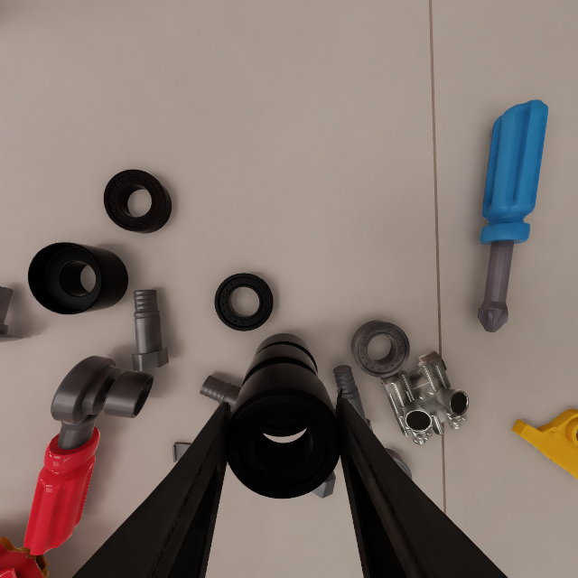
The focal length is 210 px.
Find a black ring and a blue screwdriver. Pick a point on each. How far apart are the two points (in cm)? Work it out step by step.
Black ring: at (159, 208), depth ~ 14.2 cm
Blue screwdriver: at (510, 161), depth ~ 13.5 cm
Gap across the image ~ 23.3 cm
Depth gap = 14.2 - 13.5 = 0.7 cm
Straight-line distance = sqrt(gap across the image**2 + depth gap**2) = sqrt(23.3**2 + 0.7**2) = 23.3 cm
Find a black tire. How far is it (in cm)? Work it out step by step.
Location: (323, 446)
Opposite edges: (231, 414), (341, 450)
Apparent size = sqrt((341 - 231)**2 + (450 - 414)**2) = 116 px
Actual size ~ 4.3 cm
Depth = focal length * actual size / apparent size = 210 * 4.3 / 116 = 7.8 cm
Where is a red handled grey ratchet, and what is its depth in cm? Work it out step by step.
Location: (53, 498)
Opposite edges: (25, 533), (117, 366)
Apparent size = sqrt((117 - 25)**2 + (533 - 366)**2) = 191 px
Actual size ~ 11.9 cm
Depth = focal length * actual size / apparent size = 210 * 11.9 / 191 = 13.1 cm
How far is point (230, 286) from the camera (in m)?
0.146
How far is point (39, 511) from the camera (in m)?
0.130
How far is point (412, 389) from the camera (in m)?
0.150
